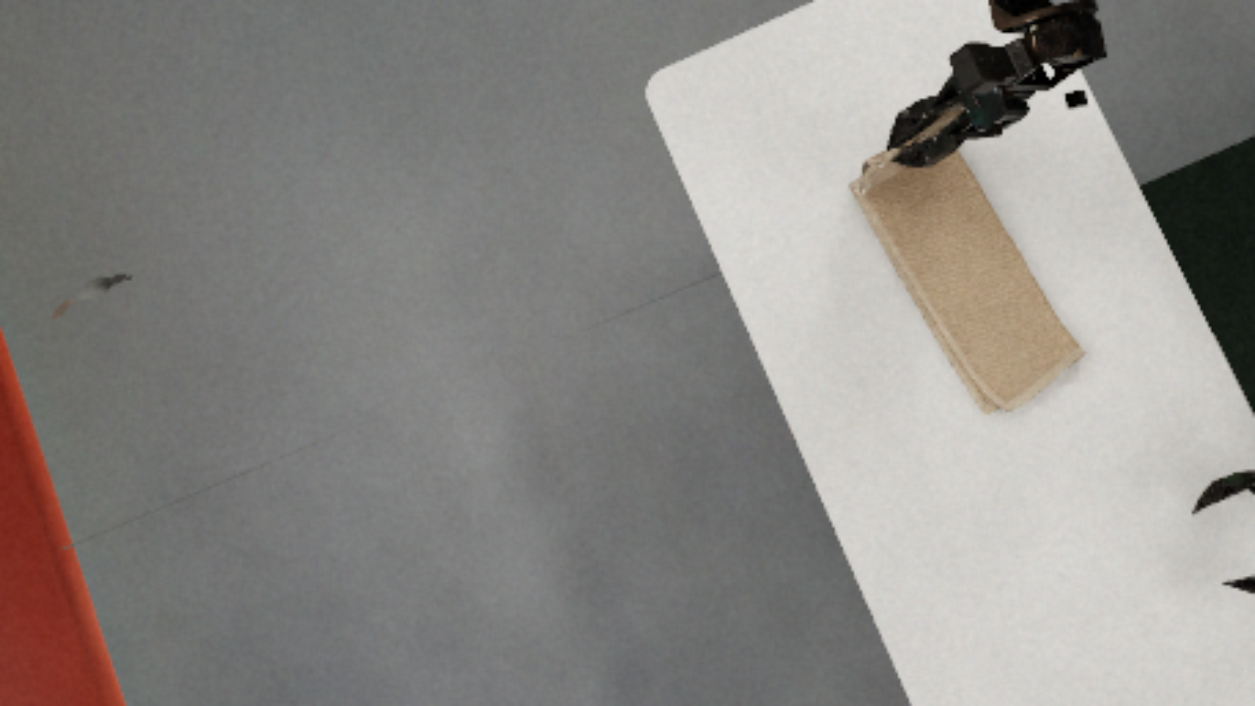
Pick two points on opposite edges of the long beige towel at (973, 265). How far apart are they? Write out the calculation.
Actual span ~ 16.7 cm
Opposite edges: (912, 299), (1015, 242)
Span in the image = sqrt((1015 - 912)**2 + (299 - 242)**2) = 118 px
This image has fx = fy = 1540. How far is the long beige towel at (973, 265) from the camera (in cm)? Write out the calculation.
Depth = focal length * actual span / span in the image = 1540 * 16.7 / 118 = 217.9 cm
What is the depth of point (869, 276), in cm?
222.5
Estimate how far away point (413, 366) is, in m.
3.10
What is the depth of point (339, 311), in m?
3.14
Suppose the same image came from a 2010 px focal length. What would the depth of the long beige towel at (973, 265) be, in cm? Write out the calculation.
Depth = focal length * actual span / span in the image = 2010 * 16.7 / 118 = 284.5 cm
